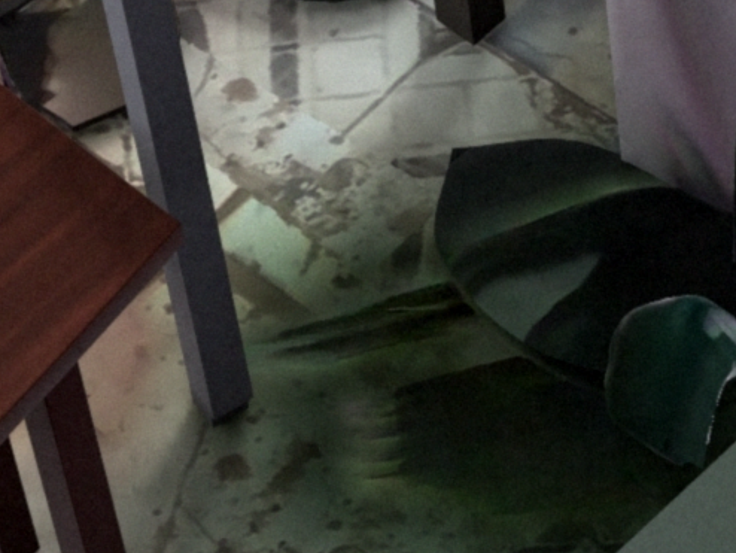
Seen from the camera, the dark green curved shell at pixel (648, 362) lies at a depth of 4.14m.
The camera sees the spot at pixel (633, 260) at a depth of 4.29m.
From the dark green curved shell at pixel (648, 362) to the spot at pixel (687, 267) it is 0.15m.
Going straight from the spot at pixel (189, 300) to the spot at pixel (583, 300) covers 0.37m.
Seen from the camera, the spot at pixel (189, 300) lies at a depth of 4.17m.
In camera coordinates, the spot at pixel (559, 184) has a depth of 4.38m.
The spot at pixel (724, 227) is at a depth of 4.28m.
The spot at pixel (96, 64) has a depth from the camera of 4.57m.
